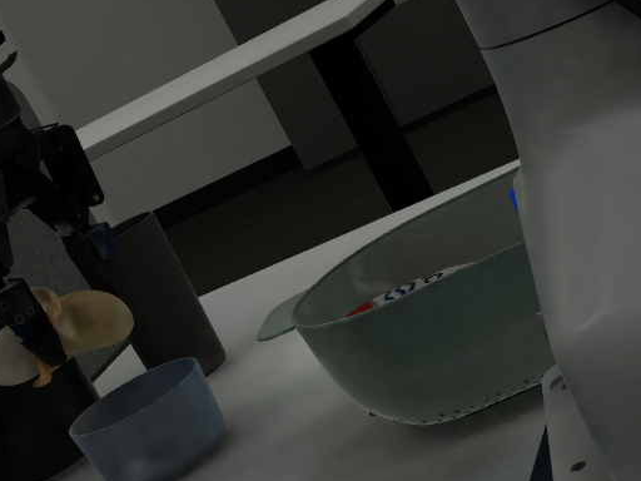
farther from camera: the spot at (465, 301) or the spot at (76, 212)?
The farther one is the spot at (76, 212).
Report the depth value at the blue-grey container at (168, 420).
It's roughly 1.040 m from the lens.
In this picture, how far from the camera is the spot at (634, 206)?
It's 0.438 m away.
